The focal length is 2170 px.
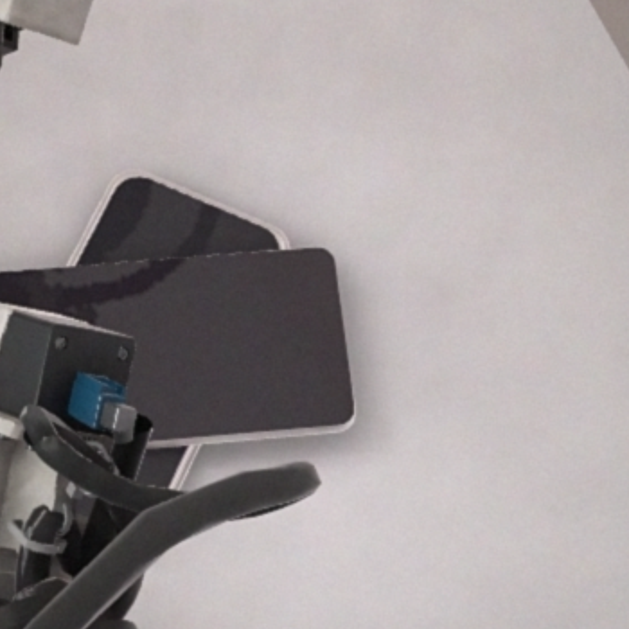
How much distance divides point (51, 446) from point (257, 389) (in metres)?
0.25

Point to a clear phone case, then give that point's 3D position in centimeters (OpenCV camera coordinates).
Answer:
(106, 194), at (-8.2, -4.7, 85.4)

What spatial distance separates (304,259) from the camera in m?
0.84

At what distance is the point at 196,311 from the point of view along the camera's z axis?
83.0cm

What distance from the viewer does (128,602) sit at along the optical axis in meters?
0.64

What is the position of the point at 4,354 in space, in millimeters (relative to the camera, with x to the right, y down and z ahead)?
(-89, 12, 619)

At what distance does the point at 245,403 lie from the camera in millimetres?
817

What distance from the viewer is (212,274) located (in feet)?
2.74

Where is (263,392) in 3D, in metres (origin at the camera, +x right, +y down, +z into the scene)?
(-0.019, 0.030, 0.820)

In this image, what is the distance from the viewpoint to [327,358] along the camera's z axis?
0.83m

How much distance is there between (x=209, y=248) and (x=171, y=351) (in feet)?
0.16

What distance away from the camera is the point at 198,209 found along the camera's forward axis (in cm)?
85.6

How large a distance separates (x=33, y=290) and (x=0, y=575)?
0.713 feet

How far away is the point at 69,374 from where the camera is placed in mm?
608

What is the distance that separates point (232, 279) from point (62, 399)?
0.23 meters
